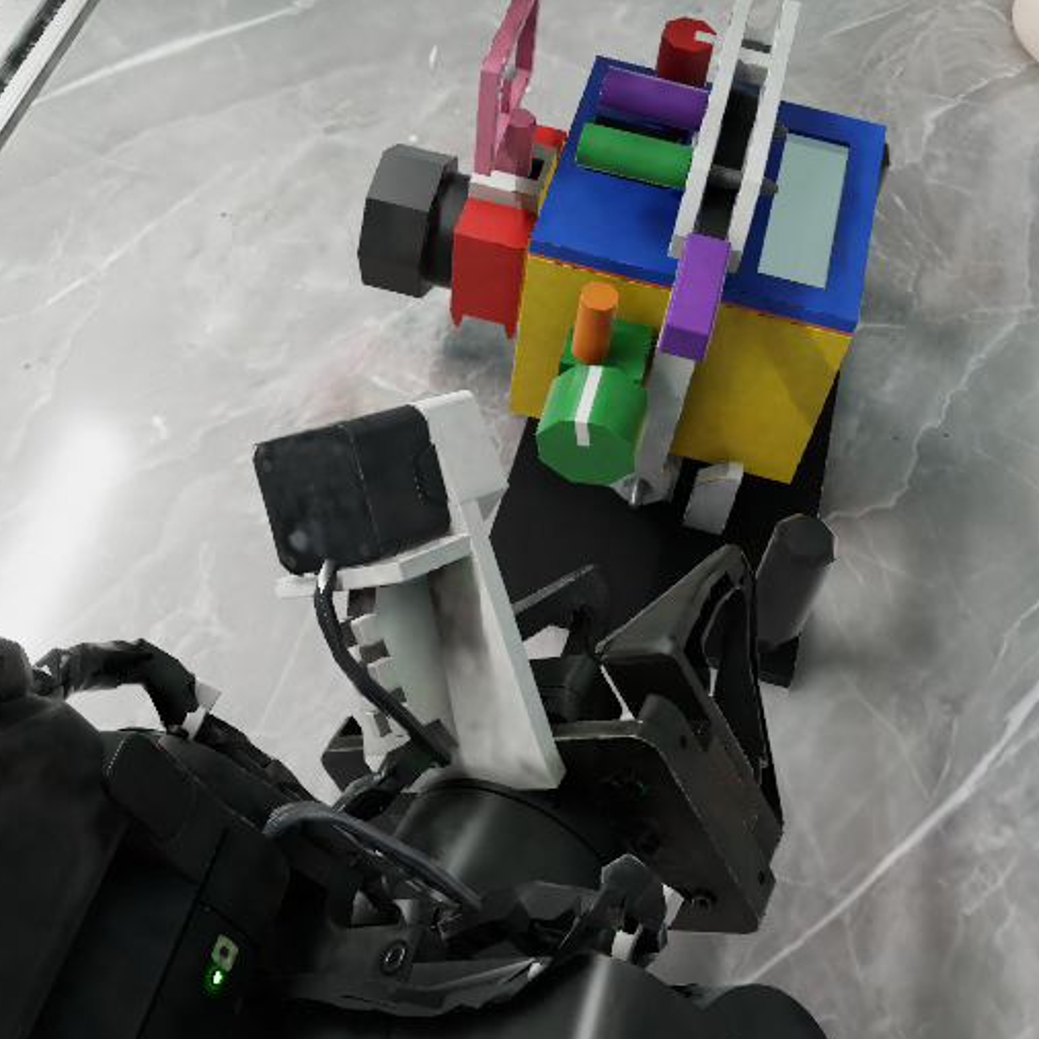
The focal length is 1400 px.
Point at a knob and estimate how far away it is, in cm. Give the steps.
Location: (602, 430)
Opposite edges: (578, 482), (606, 367)
Apparent size = √((606 − 578)² + (482 − 367)²) = 118 px
Actual size ≈ 4.0 cm
Depth = focal length × actual size / apparent size = 1400 × 4.0 / 118 = 47.5 cm
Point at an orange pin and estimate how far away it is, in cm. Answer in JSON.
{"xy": [586, 327], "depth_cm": 45.1}
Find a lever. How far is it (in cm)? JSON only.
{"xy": [680, 317], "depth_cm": 39.8}
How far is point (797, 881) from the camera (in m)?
0.472
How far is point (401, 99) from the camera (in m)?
0.687
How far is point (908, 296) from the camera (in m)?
0.645
